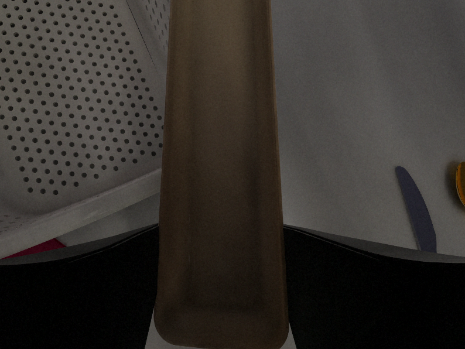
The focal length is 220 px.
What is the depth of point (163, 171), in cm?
9.5
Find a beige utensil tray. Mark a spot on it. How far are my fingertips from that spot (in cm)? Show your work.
Where the fingertips would meet: at (218, 221), depth ~ 9.9 cm
Beige utensil tray: at (215, 291), depth ~ 9.6 cm
Ahead = object depth - fingertip depth = 9.6 - 9.9 = -0.3 cm
Right of the fingertips ~ -0.1 cm
Down from the fingertips ~ 3.1 cm
Distance = sqrt(ahead**2 + right**2 + down**2) = sqrt((-0.3)**2 + (-0.1)**2 + 3.1**2) = 3.1 cm
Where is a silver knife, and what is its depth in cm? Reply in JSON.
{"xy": [418, 205], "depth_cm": 23.8}
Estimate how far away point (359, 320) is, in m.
0.042
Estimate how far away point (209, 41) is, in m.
0.122
